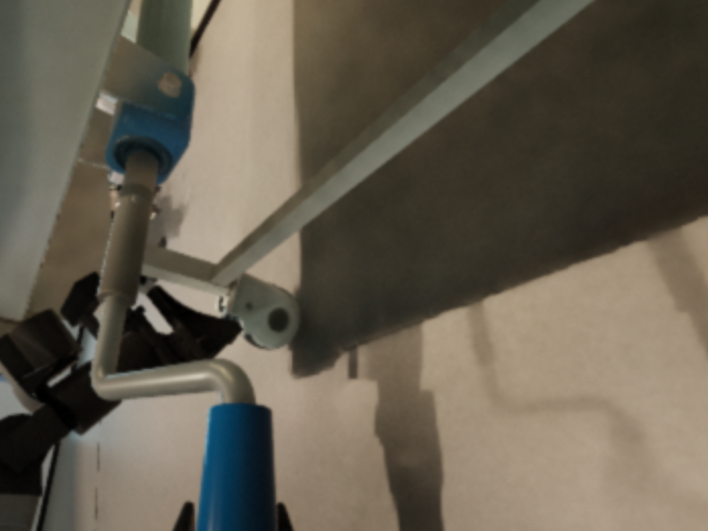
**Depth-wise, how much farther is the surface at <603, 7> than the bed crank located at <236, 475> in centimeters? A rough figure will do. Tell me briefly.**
46 centimeters behind.

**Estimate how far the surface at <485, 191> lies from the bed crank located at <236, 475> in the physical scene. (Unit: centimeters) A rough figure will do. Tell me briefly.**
It's about 54 centimeters.

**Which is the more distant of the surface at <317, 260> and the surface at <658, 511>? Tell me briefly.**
The surface at <317, 260> is the more distant one.

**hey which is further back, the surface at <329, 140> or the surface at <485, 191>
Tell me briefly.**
The surface at <329, 140> lies farther out.

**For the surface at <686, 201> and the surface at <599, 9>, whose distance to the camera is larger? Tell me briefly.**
The surface at <599, 9> is further away.

